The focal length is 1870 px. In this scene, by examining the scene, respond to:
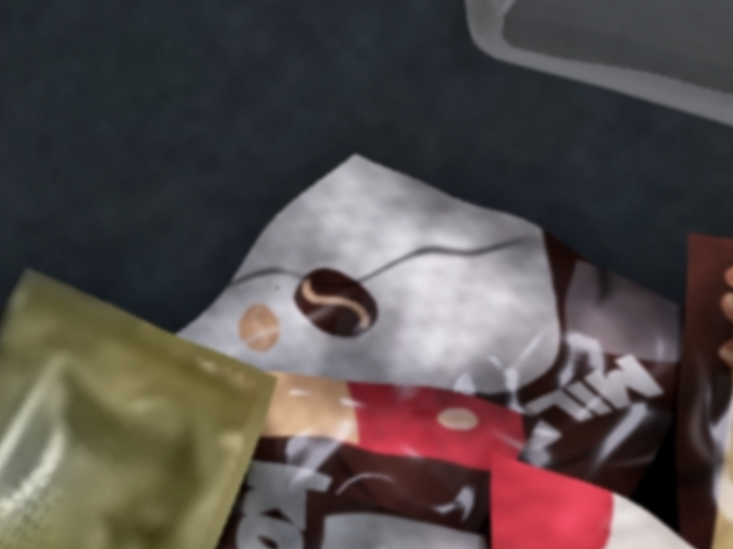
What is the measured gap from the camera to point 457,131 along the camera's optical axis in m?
0.287

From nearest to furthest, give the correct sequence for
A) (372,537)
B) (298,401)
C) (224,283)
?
(372,537), (298,401), (224,283)

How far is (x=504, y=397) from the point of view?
0.246 metres

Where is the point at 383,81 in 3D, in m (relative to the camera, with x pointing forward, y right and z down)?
(0.291, 0.003, -0.030)

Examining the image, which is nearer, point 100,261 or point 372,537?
point 372,537

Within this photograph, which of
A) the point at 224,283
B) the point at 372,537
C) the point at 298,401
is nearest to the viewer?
the point at 372,537

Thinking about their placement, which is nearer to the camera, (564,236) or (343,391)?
(343,391)

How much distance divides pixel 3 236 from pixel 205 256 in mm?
31

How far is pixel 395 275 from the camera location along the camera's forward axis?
257mm

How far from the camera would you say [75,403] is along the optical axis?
0.825 feet

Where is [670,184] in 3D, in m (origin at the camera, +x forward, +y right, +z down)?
(0.282, 0.046, -0.014)

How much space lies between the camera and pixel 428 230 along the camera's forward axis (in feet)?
0.863

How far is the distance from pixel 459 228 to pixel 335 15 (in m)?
0.051

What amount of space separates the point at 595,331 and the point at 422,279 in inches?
0.97

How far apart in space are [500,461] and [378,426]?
0.029 m

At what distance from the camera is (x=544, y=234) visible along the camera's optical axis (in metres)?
0.260

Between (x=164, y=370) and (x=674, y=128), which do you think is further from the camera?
(x=674, y=128)

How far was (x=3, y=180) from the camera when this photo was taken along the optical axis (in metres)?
0.286

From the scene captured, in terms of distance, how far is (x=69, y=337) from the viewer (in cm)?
25.8

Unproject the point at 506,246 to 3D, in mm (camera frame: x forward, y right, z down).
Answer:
(259, 19, -4)

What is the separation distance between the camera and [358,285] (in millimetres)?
258

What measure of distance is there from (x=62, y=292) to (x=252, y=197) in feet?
0.118

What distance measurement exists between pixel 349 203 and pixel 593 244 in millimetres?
38
